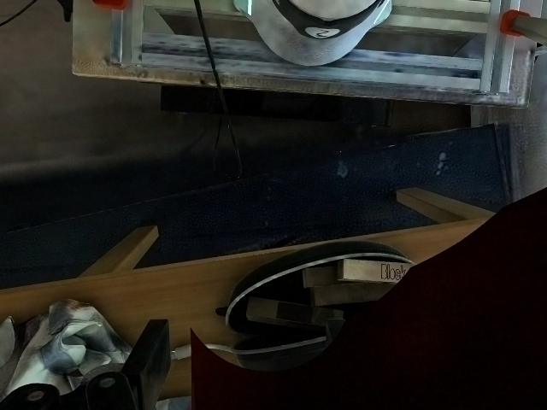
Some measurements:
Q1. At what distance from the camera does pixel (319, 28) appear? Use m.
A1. 0.421 m

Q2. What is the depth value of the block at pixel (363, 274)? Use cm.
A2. 32.7 cm

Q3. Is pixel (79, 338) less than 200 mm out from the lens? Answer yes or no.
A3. No

